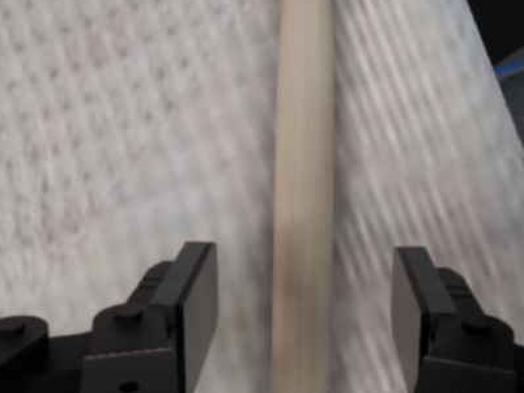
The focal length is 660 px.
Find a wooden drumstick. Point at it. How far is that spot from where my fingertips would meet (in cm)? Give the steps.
Where the fingertips would meet: pixel (303, 291), depth ≈ 15.2 cm
Wooden drumstick: pixel (299, 1), depth ≈ 18.8 cm
Forward = object depth - fingertip depth = 18.8 - 15.2 = 3.6 cm
Right of the fingertips ≈ 0.1 cm
Down from the fingertips ≈ -7.4 cm
Total distance = √(forward² + right² + down²) = √(3.6² + 0.1² + (-7.4)²) = 8.2 cm
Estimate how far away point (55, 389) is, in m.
0.11
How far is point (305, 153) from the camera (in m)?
0.18
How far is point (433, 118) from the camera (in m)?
0.20
